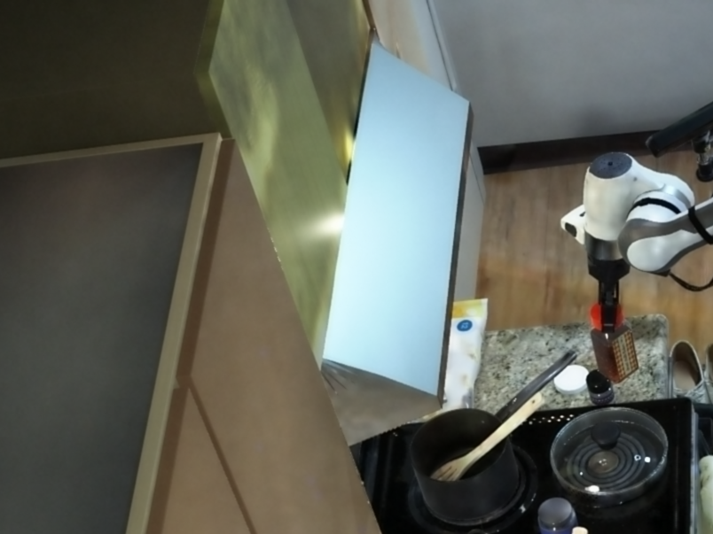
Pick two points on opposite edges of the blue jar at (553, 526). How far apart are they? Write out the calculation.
True span ≈ 6.3 cm
Endpoints: (541, 530), (577, 521)
Span in the image = √((577 − 541)² + (530 − 521)²) = 37 px
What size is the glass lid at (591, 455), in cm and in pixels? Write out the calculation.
True span ≈ 20.5 cm
Endpoints: (550, 455), (666, 455)
Span in the image = 666 − 550 = 116 px
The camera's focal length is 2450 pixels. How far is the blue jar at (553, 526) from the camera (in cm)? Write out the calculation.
Depth = focal length × true span / span in the image = 2450 × 6.3 / 37 = 417.2 cm
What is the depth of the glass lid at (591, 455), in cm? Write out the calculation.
Depth = focal length × true span / span in the image = 2450 × 20.5 / 116 = 433.0 cm
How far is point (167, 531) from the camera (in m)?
2.60
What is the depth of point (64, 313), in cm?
284.9
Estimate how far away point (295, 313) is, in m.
3.19
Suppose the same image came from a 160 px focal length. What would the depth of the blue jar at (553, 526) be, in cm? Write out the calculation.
Depth = focal length × true span / span in the image = 160 × 6.3 / 37 = 27.2 cm
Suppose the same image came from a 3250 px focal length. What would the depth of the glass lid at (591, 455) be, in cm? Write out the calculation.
Depth = focal length × true span / span in the image = 3250 × 20.5 / 116 = 574.4 cm
